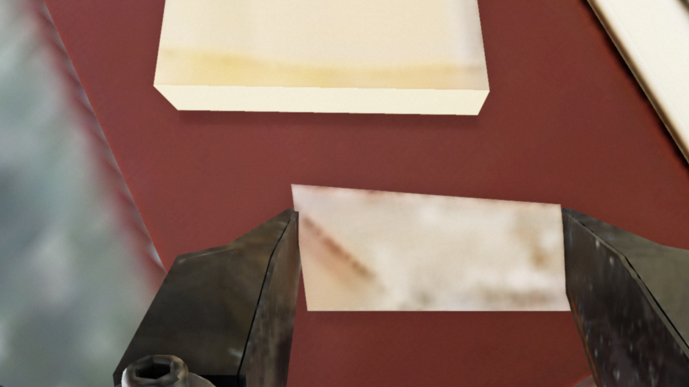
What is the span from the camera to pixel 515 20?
145 mm

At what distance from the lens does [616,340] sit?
9.6 centimetres

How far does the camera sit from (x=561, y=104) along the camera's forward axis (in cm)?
14.2

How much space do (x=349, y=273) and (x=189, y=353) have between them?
4.9cm

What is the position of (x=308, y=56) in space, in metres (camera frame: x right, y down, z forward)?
(-0.006, -0.021, 0.127)

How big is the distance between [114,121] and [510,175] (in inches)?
2.76

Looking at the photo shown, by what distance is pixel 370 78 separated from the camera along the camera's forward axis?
127 millimetres

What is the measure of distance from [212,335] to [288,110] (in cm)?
6.9

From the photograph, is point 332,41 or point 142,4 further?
point 142,4

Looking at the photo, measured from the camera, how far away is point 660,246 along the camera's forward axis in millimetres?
100

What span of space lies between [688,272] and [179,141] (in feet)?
0.288

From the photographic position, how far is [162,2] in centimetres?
14.8

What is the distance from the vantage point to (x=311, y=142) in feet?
0.470

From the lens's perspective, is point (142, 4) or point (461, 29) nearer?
point (461, 29)

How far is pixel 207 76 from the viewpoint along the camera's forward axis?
0.419ft

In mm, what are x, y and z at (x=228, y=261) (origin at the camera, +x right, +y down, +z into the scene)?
(-13, 8, 96)

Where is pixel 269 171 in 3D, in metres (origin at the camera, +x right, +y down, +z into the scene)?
(-0.013, -0.004, 0.143)

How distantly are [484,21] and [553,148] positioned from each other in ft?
0.084

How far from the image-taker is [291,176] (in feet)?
0.468
